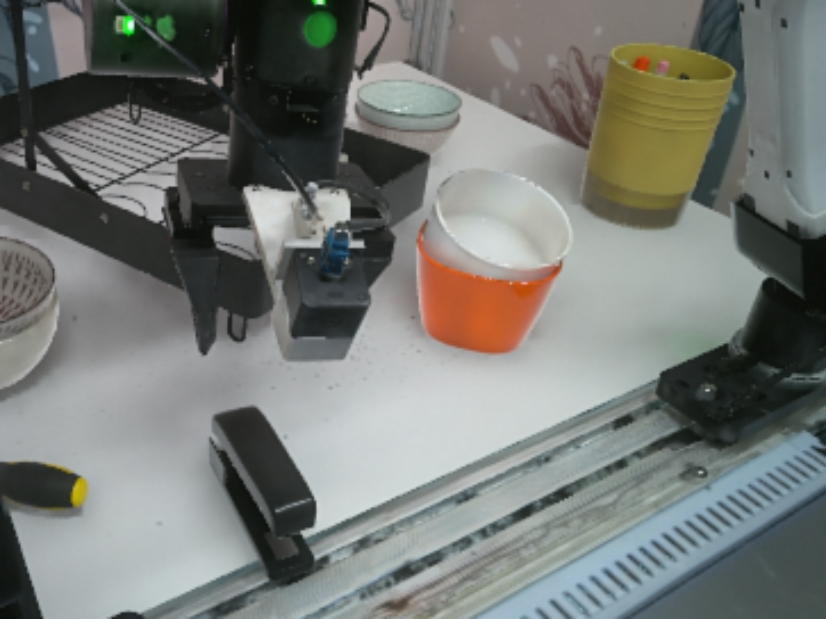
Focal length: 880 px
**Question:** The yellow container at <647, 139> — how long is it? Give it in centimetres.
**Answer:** 18.8

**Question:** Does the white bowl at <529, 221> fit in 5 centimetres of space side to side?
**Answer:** Nope.

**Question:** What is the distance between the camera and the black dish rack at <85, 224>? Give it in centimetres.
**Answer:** 73.0

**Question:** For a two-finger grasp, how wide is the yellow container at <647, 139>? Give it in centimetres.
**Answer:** 10.9

